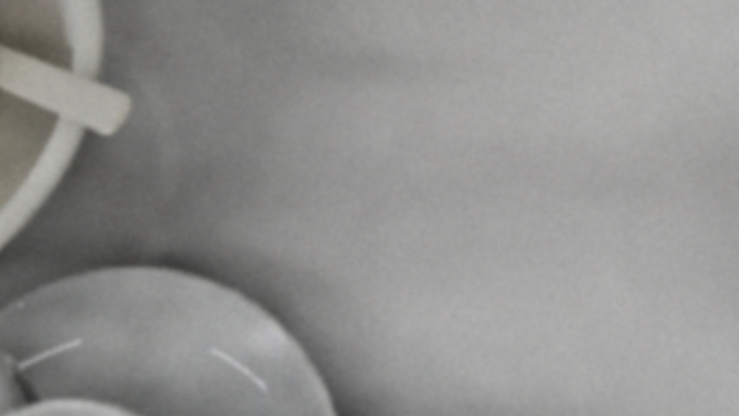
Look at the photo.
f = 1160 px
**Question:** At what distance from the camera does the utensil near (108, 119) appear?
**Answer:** 296 mm.

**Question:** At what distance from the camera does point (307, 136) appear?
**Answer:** 369 mm.

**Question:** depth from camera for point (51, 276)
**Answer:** 359 mm.

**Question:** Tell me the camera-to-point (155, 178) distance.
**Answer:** 367 mm.

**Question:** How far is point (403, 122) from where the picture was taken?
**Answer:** 369 mm.

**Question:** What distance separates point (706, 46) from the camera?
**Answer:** 373 mm.

